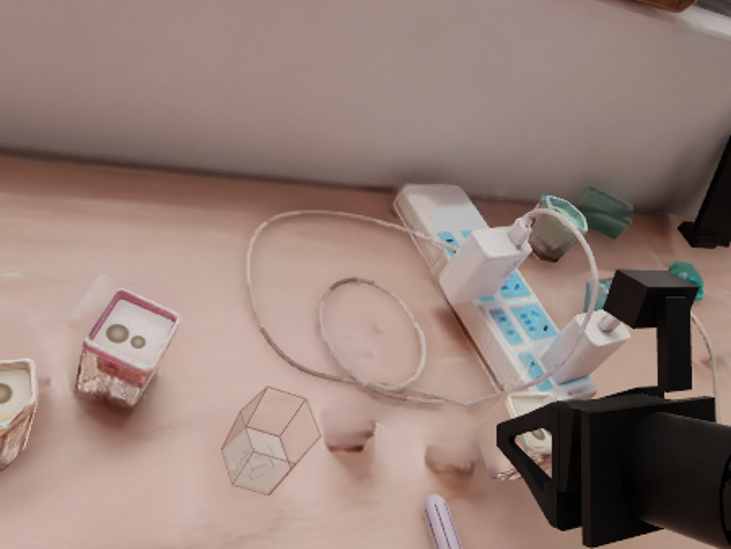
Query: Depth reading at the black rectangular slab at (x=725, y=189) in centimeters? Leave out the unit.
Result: 79.2
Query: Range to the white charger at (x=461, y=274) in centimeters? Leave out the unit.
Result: 52.6
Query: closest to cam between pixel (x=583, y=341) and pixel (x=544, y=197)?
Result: pixel (x=583, y=341)
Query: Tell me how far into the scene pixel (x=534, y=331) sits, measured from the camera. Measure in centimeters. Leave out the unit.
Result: 56.0
